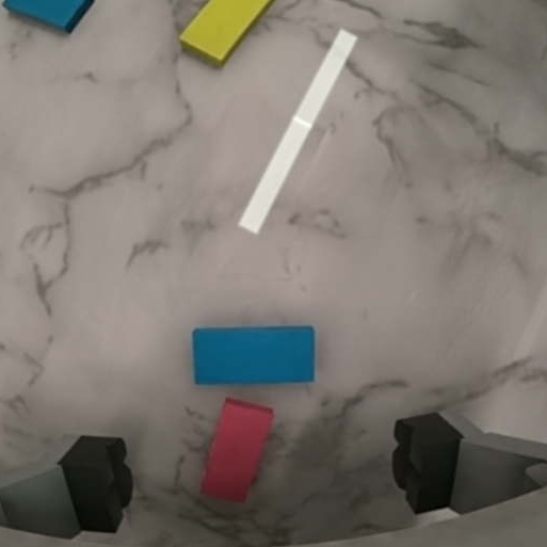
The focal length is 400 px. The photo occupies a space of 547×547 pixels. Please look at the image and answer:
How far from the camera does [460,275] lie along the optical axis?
14.8 centimetres

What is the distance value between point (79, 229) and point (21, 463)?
11.2cm

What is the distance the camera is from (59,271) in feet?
0.453

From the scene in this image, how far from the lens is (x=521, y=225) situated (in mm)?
149

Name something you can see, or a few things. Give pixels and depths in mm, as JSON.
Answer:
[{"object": "blue block", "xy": [257, 357], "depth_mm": 138}, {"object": "pink block", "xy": [238, 452], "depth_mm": 141}, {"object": "yellow block", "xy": [218, 34], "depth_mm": 129}]

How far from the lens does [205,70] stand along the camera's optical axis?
0.136 m

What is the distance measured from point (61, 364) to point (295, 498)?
0.368 feet

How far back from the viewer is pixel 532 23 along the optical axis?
142 millimetres

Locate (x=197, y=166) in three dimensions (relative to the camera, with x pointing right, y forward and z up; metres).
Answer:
(-0.027, 0.139, 0.039)

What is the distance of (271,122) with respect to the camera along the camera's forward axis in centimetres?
13.9

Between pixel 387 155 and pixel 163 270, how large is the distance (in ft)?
0.308

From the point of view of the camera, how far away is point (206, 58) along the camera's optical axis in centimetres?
13.4

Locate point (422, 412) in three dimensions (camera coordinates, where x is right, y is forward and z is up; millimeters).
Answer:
(63, 152, -57)

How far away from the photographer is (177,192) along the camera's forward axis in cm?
13.9

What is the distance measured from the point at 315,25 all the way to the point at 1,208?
0.481 ft
